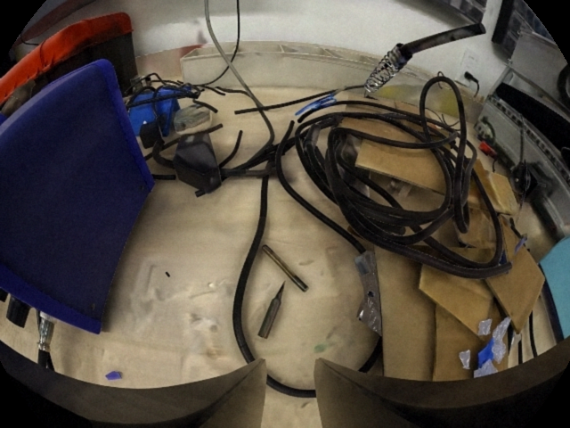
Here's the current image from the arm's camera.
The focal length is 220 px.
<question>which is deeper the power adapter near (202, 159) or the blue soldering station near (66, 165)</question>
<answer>power adapter</answer>
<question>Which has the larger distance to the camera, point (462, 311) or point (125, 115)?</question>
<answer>point (125, 115)</answer>
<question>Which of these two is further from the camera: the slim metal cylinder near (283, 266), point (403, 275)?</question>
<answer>slim metal cylinder near (283, 266)</answer>
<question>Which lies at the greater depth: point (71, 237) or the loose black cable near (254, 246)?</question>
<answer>loose black cable near (254, 246)</answer>
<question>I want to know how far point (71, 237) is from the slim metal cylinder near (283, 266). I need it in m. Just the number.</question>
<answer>0.148</answer>
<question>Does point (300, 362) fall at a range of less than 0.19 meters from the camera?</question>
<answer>Yes.</answer>
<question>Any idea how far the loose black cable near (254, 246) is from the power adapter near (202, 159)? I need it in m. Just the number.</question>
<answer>0.097</answer>
